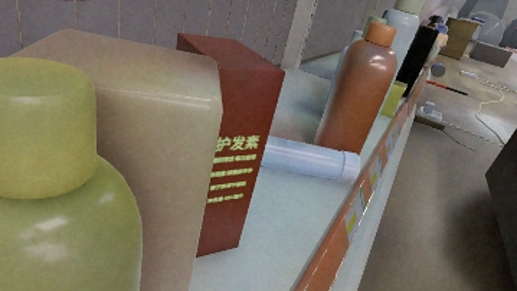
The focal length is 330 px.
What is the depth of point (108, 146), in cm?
13.4
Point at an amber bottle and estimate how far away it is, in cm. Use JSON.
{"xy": [362, 64], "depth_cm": 44.9}
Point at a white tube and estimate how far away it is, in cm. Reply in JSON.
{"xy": [313, 160], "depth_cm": 45.0}
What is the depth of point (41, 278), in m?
0.086
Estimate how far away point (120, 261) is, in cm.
10.1
